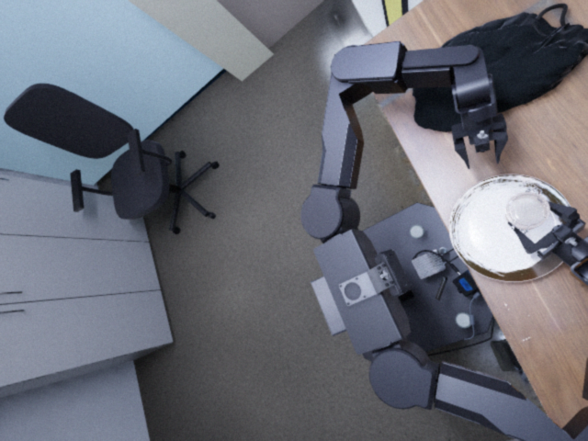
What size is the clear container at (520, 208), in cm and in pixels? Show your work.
Real size ≈ 7.9 cm
Edges: (518, 194), (536, 227)
Size in pixels = √((536 − 518)² + (227 − 194)²) = 38 px
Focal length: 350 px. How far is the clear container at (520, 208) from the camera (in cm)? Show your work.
Depth = focal length × real size / size in pixels = 350 × 7.9 / 38 = 72.8 cm
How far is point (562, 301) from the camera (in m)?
0.791
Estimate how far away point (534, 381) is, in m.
0.802
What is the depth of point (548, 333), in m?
0.799
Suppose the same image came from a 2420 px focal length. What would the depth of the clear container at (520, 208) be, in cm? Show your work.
Depth = focal length × real size / size in pixels = 2420 × 7.9 / 38 = 503.1 cm
